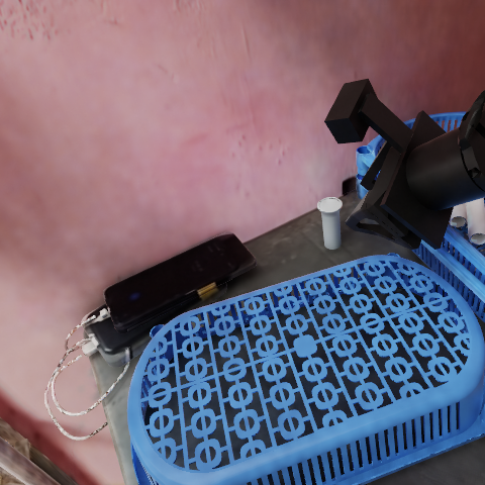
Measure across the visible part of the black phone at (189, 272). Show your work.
Physical size ≈ 17.5 cm
Edge pixels: (110, 313), (244, 245)
Apparent size = √((244 − 110)² + (313 − 245)²) = 150 px
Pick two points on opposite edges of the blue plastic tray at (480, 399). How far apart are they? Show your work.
Physical size ≈ 29.9 cm
Edge pixels: (130, 442), (482, 334)
Apparent size = √((482 − 130)² + (442 − 334)²) = 368 px
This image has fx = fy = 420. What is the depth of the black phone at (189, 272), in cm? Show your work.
Distance = focal length × physical size ÷ apparent size = 420 × 17.5 ÷ 150 = 49.0 cm
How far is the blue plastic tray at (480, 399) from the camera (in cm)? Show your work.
Distance = focal length × physical size ÷ apparent size = 420 × 29.9 ÷ 368 = 34.1 cm
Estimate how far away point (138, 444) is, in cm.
31.9
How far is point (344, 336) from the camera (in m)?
0.369
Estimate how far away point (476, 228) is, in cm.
46.2
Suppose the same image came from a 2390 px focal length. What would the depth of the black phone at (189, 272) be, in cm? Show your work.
Distance = focal length × physical size ÷ apparent size = 2390 × 17.5 ÷ 150 = 278.8 cm
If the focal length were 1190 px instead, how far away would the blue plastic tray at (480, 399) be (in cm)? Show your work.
Distance = focal length × physical size ÷ apparent size = 1190 × 29.9 ÷ 368 = 96.7 cm
